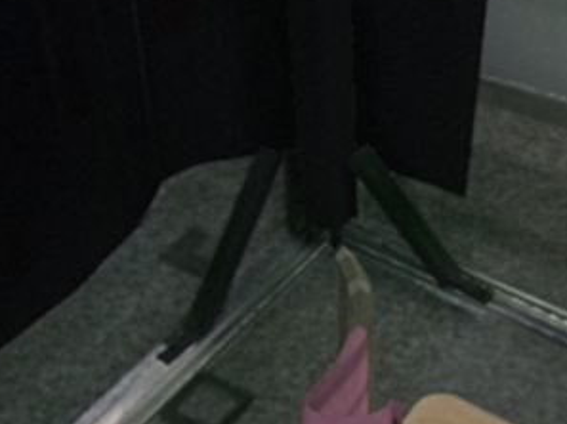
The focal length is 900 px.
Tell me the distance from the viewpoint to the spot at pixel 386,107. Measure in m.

1.60

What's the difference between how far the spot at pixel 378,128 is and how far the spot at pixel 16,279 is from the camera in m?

0.28

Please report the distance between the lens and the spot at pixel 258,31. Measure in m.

1.56

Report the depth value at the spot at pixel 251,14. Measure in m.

1.54

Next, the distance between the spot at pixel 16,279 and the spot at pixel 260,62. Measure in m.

0.56

